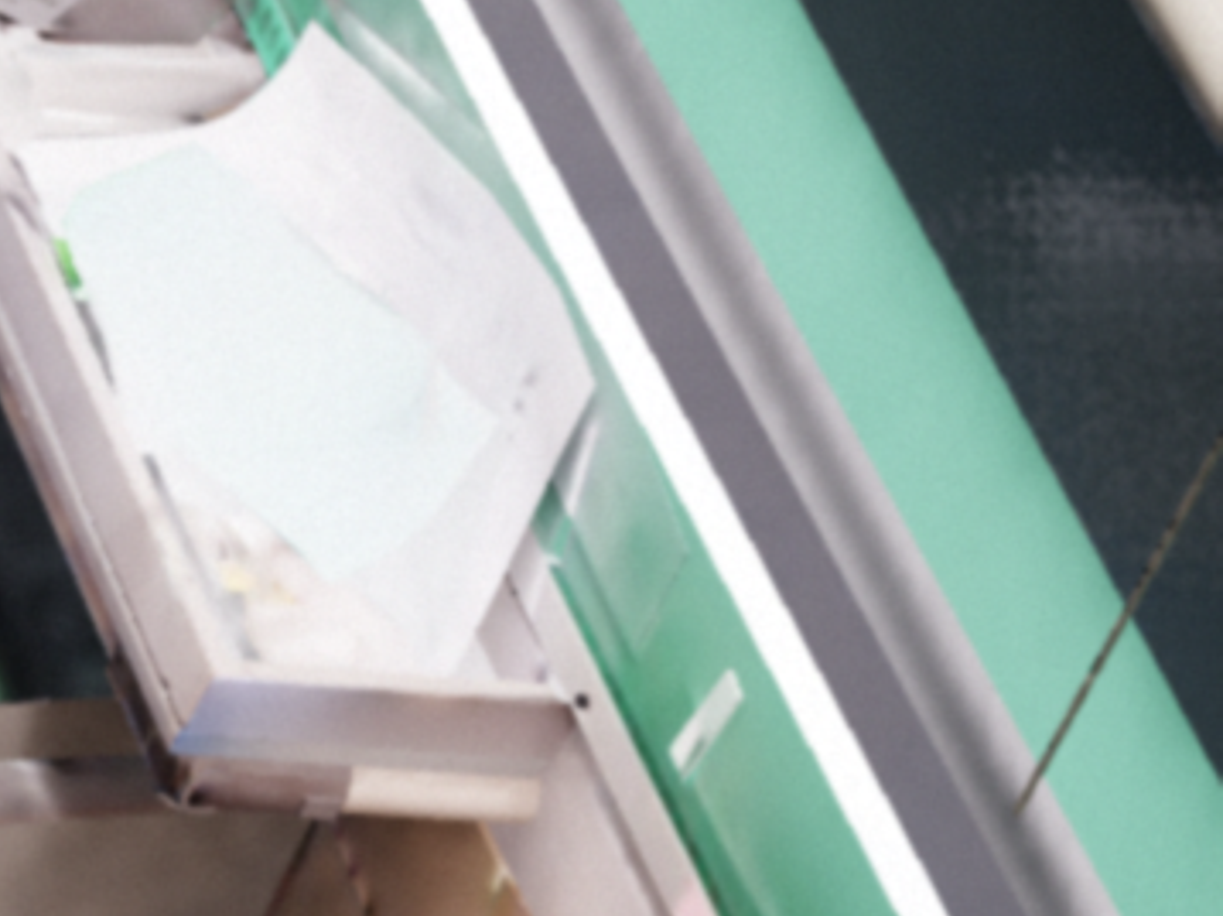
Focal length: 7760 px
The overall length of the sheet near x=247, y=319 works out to 0.20 m.
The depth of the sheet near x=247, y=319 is 3.14 m.
